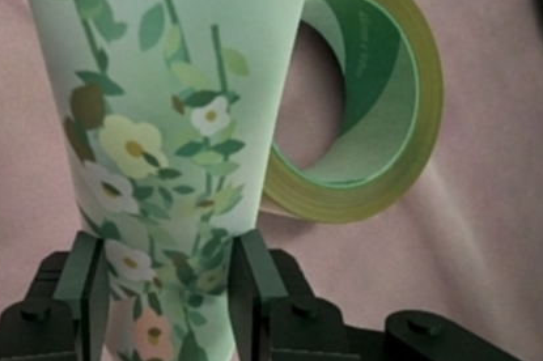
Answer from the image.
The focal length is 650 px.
**Question:** Quick one: lateral offset from the jaws to the spot at (387, 123), in metres? Positive means left.
**Answer:** -0.099

**Question:** on the wrist cam picture how far up or down is the spot at (387, 123) from where the fingers aim
Use metres. Count down as positive.
**Answer:** -0.007

**Question:** Is the gripper going to be short of the spot at (387, 123) even after moving 0.3 m in the direction it points?
**Answer:** no

